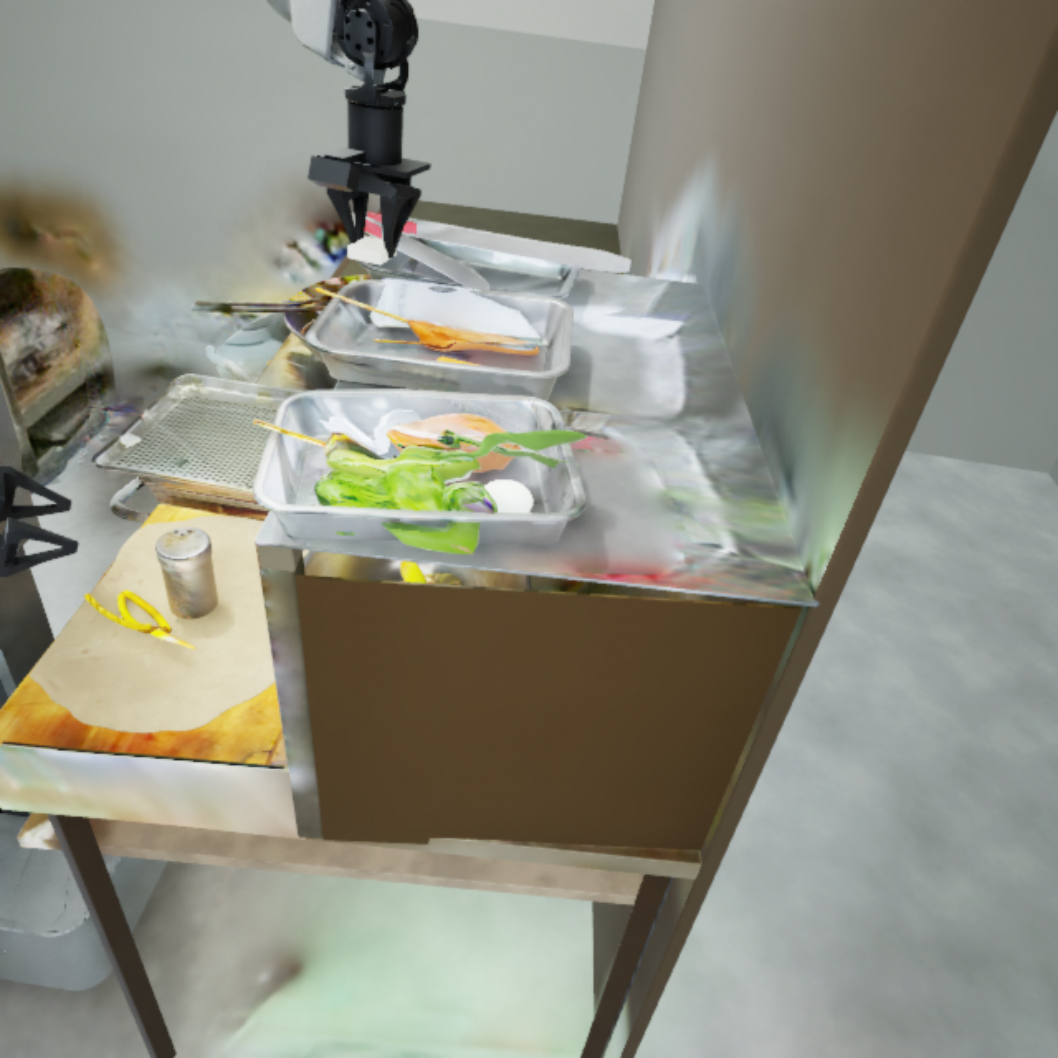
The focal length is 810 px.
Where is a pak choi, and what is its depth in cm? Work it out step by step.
Location: (343, 460)
Edges: (455, 433), (455, 481)
Span in the image = 481 - 433 = 48 px
Real span ~ 4.3 cm
Depth = focal length * real span / span in the image = 810 * 4.3 / 48 = 72.6 cm
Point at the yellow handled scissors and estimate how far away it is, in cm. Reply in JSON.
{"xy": [156, 615], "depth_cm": 106.8}
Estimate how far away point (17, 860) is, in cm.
135.5
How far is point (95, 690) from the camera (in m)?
0.975
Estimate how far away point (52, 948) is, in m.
1.288
